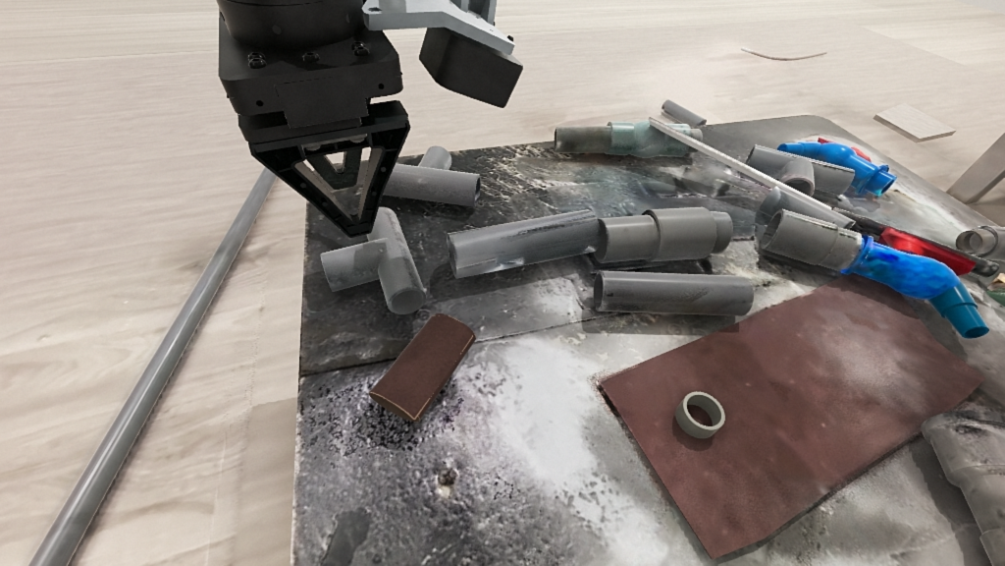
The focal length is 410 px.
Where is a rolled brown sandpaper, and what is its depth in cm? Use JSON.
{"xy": [438, 348], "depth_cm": 23.1}
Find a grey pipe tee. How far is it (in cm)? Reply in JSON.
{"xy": [400, 299], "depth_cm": 27.6}
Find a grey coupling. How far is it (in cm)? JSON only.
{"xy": [642, 243], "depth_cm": 29.0}
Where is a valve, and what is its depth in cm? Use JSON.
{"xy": [637, 140], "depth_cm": 39.7}
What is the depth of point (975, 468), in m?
0.197
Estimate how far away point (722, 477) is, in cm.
20.7
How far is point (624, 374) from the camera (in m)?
0.245
